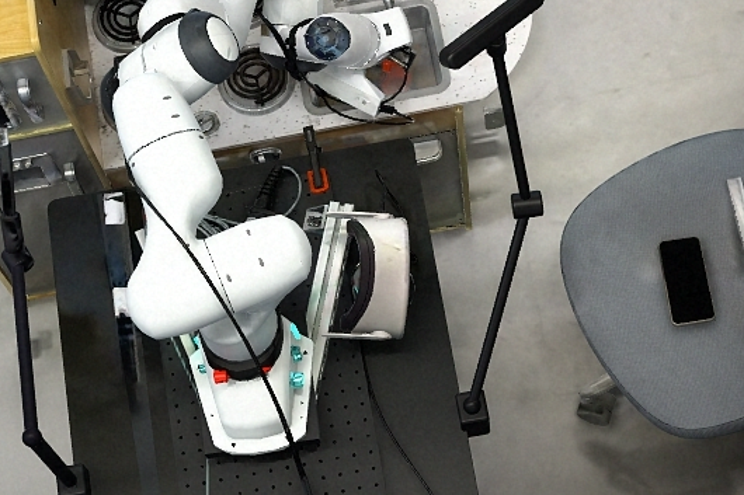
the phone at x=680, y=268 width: 7 centimetres.
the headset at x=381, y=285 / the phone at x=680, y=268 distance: 62 centimetres.
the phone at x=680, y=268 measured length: 15 centimetres.
